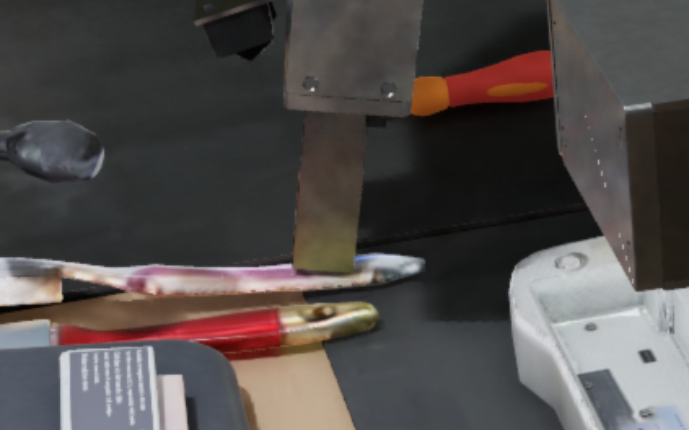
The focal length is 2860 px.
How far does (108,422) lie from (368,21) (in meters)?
0.161

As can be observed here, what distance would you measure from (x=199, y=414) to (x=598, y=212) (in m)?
0.368

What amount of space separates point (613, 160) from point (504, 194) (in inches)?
21.24

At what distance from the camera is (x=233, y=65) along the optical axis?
1301mm

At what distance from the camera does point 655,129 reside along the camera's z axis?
606 millimetres

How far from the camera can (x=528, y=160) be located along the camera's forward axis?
3.899 feet

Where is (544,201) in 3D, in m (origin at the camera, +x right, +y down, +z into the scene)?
(0.080, -0.006, 1.156)

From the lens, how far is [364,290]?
3.630 feet

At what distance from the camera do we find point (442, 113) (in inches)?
48.66

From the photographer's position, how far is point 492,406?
1.023 metres

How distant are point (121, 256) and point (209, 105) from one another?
137 mm

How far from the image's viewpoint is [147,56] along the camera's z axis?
1.320 metres

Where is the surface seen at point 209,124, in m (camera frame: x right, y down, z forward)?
(-0.059, -0.040, 1.249)

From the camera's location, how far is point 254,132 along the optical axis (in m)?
1.238
